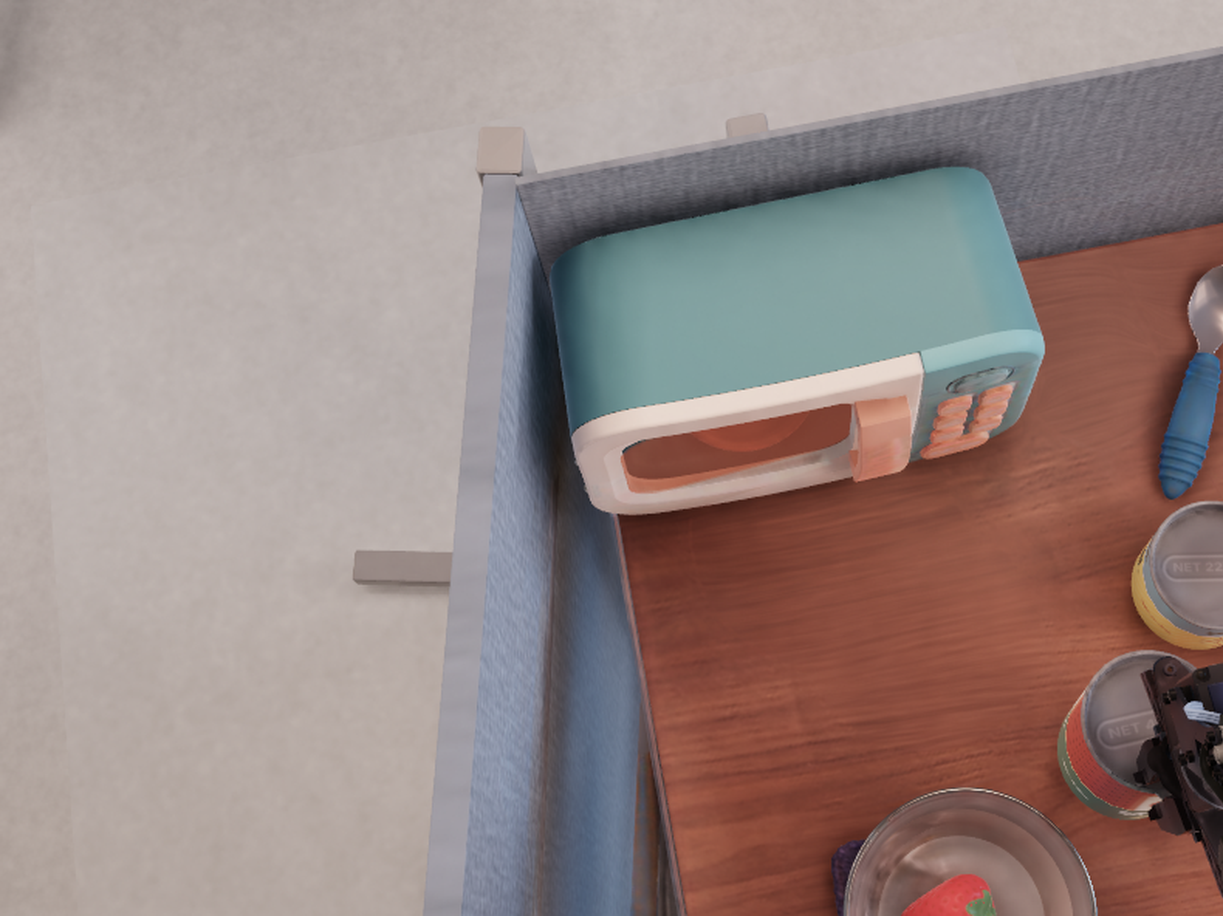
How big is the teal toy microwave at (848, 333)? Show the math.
Real size: about 22.5 cm
Endpoints: (565, 392), (1029, 297)
Size in the image = sqrt((1029 - 565)^2 + (392 - 297)^2) = 474 px
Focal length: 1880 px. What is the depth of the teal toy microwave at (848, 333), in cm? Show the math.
Depth = focal length * real size / size in the image = 1880 * 22.5 / 474 = 89.2 cm
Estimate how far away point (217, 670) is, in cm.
171.5
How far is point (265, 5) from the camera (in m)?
1.955
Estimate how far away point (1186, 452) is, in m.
1.000
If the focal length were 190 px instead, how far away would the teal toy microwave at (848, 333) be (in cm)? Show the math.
Depth = focal length * real size / size in the image = 190 * 22.5 / 474 = 9.0 cm
